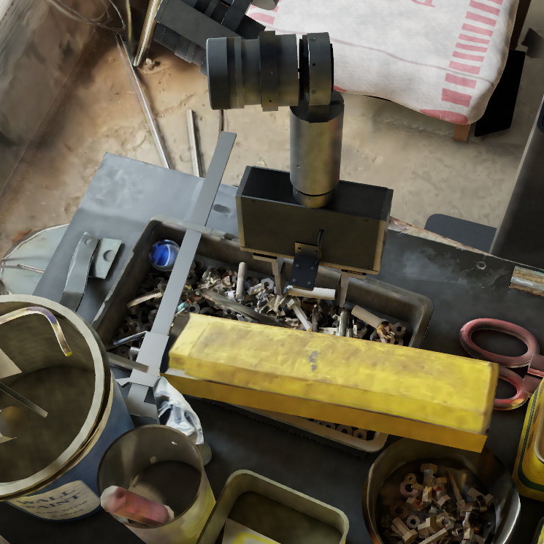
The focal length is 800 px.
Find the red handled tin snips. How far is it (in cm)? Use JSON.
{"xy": [538, 366], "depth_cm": 91.5}
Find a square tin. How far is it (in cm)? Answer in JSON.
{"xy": [277, 531], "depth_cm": 85.5}
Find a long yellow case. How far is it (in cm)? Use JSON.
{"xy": [342, 378], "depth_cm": 80.0}
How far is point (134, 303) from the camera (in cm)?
97.1
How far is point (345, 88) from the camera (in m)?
1.946
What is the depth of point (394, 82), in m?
1.874
